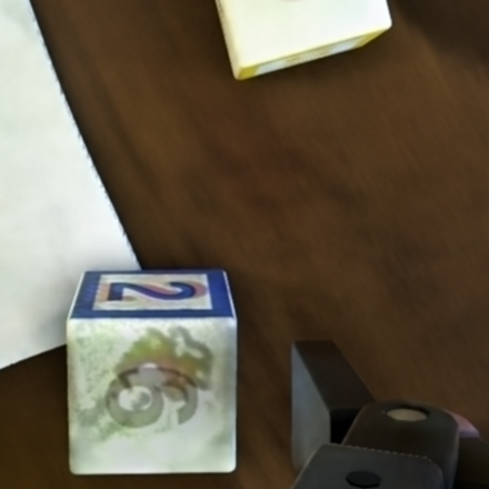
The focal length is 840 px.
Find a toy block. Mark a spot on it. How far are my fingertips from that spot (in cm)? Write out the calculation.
Where the fingertips would meet: pixel (140, 393), depth ~ 14.8 cm
Toy block: pixel (145, 358), depth ~ 14.9 cm
Forward = object depth - fingertip depth = 14.9 - 14.8 = 0.1 cm
Right of the fingertips ~ 0.1 cm
Down from the fingertips ~ -0.6 cm
Distance = sqrt(forward**2 + right**2 + down**2) = sqrt(0.1**2 + 0.1**2 + (-0.6)**2) = 0.6 cm
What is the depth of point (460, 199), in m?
0.18
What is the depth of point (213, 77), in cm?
18.1
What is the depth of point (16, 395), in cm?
18.4
